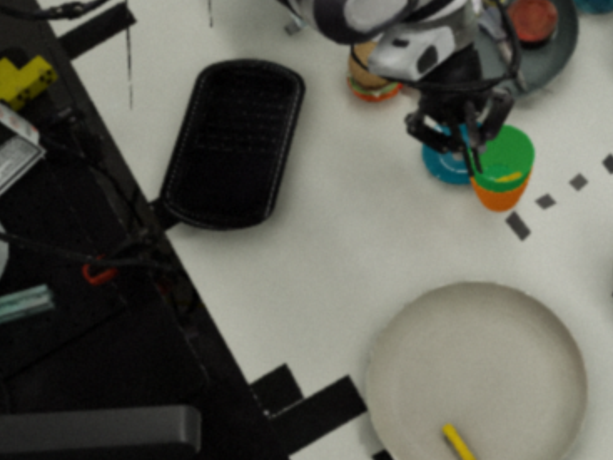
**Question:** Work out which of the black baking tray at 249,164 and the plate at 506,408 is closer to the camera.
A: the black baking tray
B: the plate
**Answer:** B

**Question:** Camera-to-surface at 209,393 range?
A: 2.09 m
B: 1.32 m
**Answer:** A

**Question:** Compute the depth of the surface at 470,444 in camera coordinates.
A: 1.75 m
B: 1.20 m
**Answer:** B

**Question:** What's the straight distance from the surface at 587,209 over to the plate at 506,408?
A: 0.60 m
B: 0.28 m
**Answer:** B

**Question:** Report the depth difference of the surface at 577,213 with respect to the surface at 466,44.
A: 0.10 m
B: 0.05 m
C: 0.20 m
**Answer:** C

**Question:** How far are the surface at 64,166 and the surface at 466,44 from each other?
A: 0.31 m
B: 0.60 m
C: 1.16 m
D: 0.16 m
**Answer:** B

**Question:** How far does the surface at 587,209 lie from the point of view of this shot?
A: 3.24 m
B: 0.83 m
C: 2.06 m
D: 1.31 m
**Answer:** D

